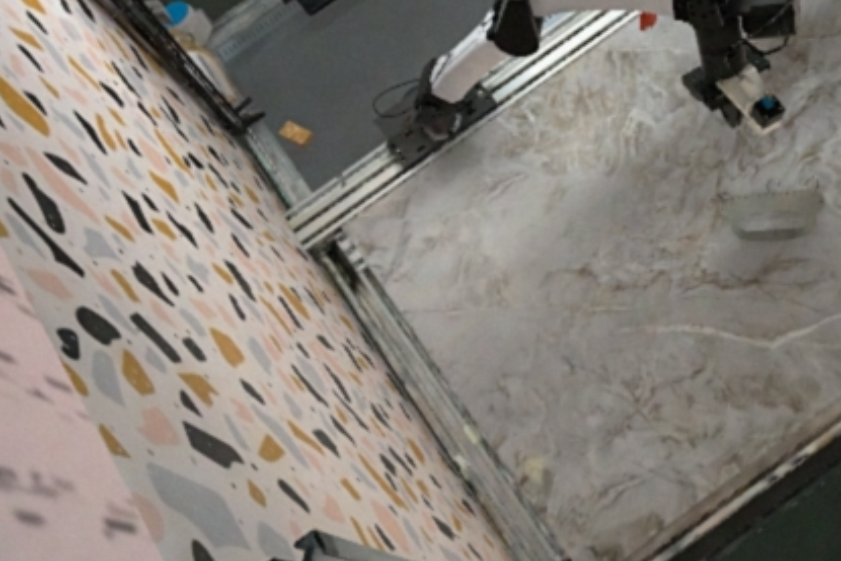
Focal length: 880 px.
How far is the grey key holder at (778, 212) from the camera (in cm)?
126.1
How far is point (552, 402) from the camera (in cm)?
130.5
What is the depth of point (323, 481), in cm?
67.5
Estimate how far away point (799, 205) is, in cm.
133.1
